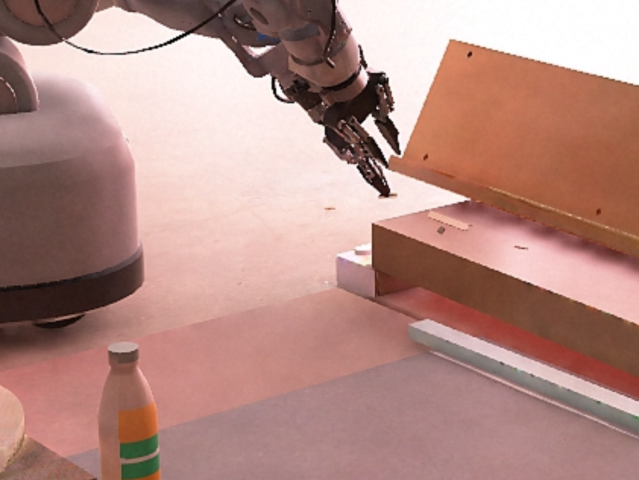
(1) what depth is the orange drink bottle at <116, 420> at
Solution: 1.68 meters.
(2) How far is the large wooden panel at <522, 128> from where the picture was taken?
Solution: 2.46 meters.
(3) In this picture, how far from the camera is the point at <413, 274>?
Solution: 2.40 meters.
(4) Which sits in front relative to the camera, the point at <402, 456> or the point at <387, 284>?
Solution: The point at <402, 456>.
(5) The orange drink bottle at <116, 420> from the large wooden panel at <522, 128>, distance?
Solution: 0.96 meters.
